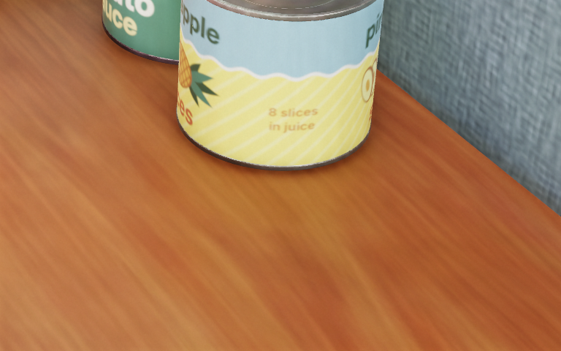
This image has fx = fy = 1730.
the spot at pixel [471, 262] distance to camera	523mm
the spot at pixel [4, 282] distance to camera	499mm
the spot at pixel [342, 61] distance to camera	543mm
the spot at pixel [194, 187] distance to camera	547mm
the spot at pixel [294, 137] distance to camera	552mm
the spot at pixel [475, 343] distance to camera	490mm
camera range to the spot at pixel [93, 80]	599mm
